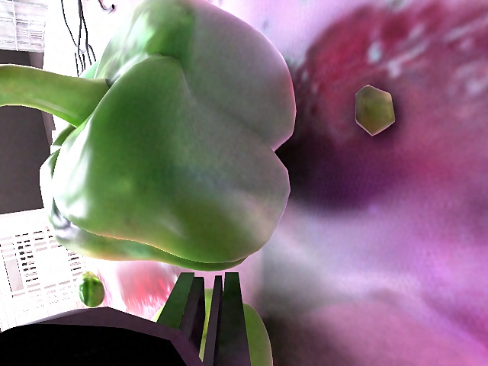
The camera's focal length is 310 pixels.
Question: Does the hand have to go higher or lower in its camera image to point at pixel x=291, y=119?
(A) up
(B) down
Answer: A

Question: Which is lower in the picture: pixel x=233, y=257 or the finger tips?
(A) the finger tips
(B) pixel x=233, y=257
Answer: A

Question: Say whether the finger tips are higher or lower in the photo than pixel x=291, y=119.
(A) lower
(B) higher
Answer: A

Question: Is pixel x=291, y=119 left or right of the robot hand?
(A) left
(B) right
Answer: B

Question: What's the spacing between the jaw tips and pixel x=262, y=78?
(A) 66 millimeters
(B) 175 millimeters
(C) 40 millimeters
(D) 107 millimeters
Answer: A

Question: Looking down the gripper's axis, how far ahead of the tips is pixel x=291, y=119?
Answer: 17 millimeters

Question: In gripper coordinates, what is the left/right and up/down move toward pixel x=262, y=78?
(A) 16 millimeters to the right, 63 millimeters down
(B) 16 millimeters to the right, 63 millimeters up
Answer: B

